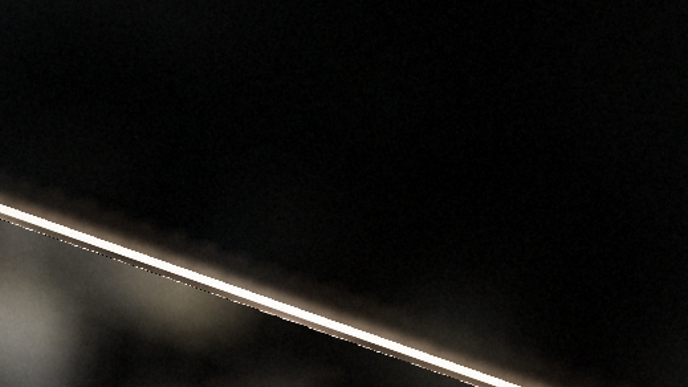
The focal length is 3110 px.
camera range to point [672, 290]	3.53 metres
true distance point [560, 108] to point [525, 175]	0.10 metres
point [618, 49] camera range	3.38 metres
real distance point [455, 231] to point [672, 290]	0.26 metres
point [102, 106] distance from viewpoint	3.61 metres
